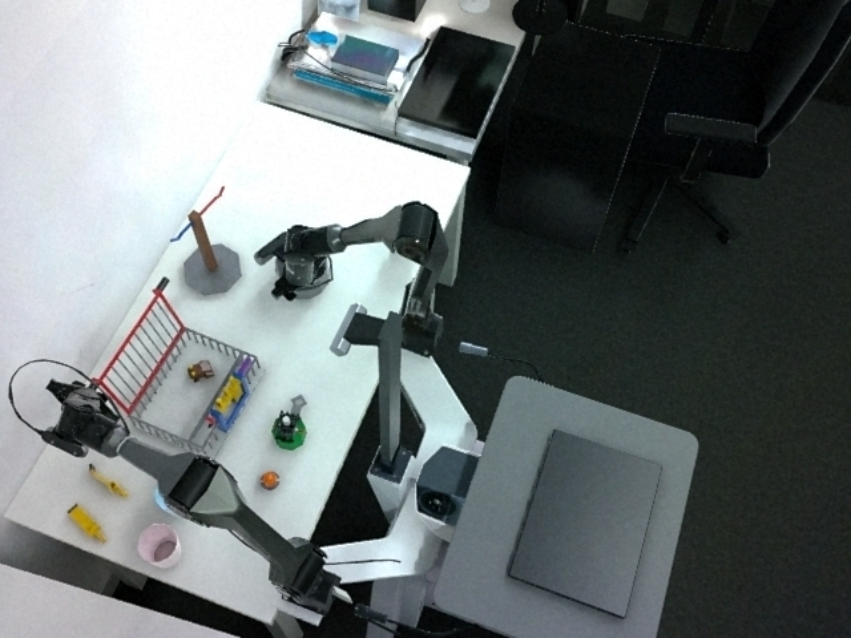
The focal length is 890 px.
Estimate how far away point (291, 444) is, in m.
1.859
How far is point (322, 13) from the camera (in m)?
2.413
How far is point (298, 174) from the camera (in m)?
2.247
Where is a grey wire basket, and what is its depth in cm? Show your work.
Position in the image: (177, 411)
Opposite edges: (127, 336), (240, 413)
Size in the image = √((240 - 127)² + (413 - 336)²) = 137 px
Actual size ≈ 28.9 cm
Distance from the camera = focal length × actual size / size in the image = 890 × 28.9 / 137 = 187.7 cm
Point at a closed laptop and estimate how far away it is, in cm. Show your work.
Position in the image: (580, 505)
Opposite edges: (566, 597), (612, 449)
Size in the image = √((612 - 566)² + (597 - 449)²) = 155 px
Actual size ≈ 31.7 cm
Distance from the camera = focal length × actual size / size in the image = 890 × 31.7 / 155 = 182.0 cm
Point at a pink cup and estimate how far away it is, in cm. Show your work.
Position in the image: (161, 541)
Opposite edges: (137, 545), (180, 545)
Size in the image = 180 - 137 = 43 px
Actual size ≈ 8.4 cm
Distance from the camera = focal length × actual size / size in the image = 890 × 8.4 / 43 = 173.9 cm
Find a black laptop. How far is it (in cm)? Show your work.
Position in the image: (455, 104)
Opposite edges: (420, 65), (494, 97)
Size in the image = √((494 - 420)² + (97 - 65)²) = 81 px
Actual size ≈ 22.6 cm
Distance from the camera = focal length × actual size / size in the image = 890 × 22.6 / 81 = 248.3 cm
